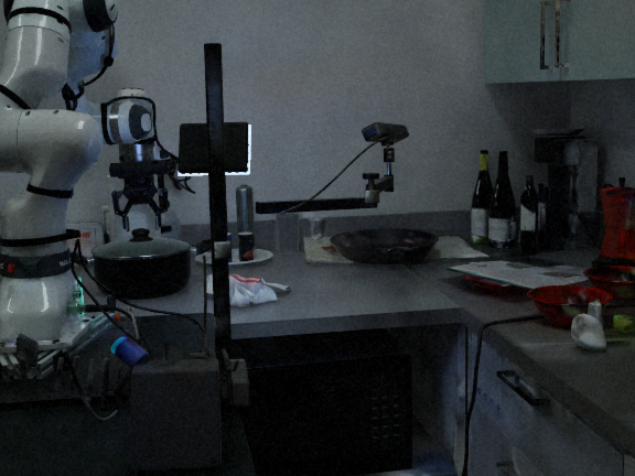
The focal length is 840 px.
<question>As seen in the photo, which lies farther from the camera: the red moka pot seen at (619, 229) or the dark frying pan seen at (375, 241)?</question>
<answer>The dark frying pan.</answer>
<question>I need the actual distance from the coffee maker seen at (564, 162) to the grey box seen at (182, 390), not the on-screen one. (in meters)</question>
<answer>1.69 m.</answer>
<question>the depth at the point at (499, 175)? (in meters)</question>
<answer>2.53 m.</answer>
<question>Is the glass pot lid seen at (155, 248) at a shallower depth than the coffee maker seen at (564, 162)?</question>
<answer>Yes.</answer>
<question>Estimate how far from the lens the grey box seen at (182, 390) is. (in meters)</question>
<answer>1.05 m.</answer>
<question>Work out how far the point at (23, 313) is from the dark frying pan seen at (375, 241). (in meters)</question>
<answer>1.38 m.</answer>
